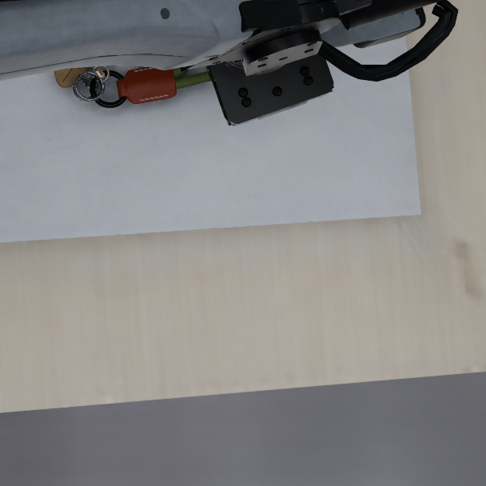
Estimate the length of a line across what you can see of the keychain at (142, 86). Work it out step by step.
Physical span ~ 8.9 cm
Endpoints: (60, 86), (188, 86)
Span in the image = 188 - 60 = 128 px
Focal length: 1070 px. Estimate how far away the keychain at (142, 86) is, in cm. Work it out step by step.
Depth = focal length * physical span / span in the image = 1070 * 8.9 / 128 = 74.4 cm
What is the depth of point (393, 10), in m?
0.533
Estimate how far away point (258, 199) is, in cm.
75.3
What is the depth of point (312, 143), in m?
0.757
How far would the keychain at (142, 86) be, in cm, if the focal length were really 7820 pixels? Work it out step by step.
Depth = focal length * physical span / span in the image = 7820 * 8.9 / 128 = 543.7 cm
